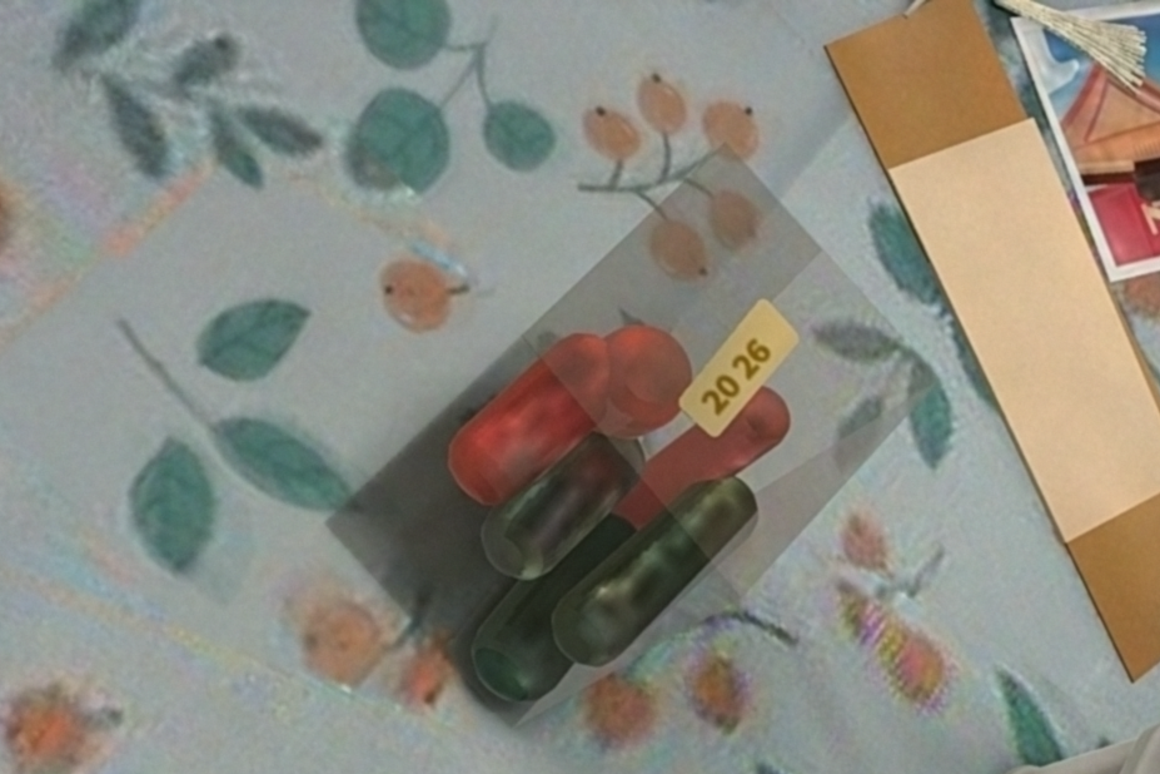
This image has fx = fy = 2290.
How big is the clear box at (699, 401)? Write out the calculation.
Actual size ≈ 14.1 cm
Edges: (438, 649), (840, 268)
Size in pixels = √((840 - 438)² + (649 - 268)²) = 554 px
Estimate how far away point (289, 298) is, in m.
0.599
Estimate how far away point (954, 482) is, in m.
0.689
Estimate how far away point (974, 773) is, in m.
0.666
